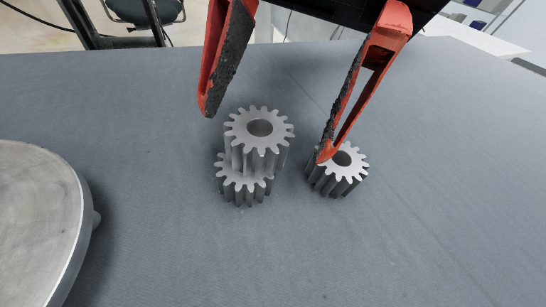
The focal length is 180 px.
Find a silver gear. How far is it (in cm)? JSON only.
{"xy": [249, 135], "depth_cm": 10.0}
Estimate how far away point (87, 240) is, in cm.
7.9
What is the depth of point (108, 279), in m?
0.094
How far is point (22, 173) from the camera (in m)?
0.088
